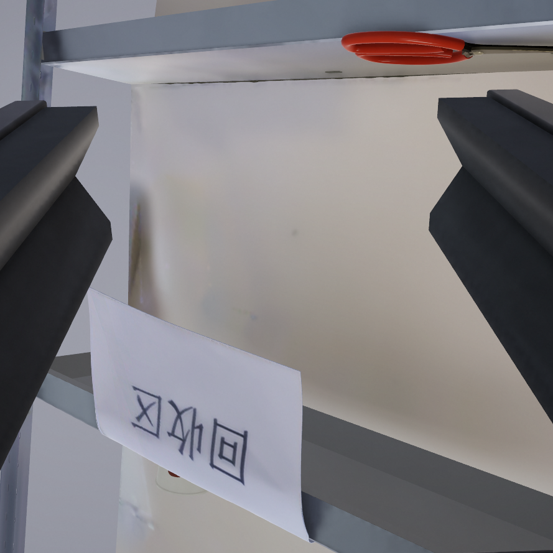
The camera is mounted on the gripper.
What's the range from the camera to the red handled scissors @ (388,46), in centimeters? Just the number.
54
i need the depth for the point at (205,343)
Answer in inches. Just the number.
24
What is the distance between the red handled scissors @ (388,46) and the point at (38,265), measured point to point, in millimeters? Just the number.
499
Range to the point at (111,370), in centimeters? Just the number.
73
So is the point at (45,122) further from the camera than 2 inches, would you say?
Yep
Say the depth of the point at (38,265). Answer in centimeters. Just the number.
8
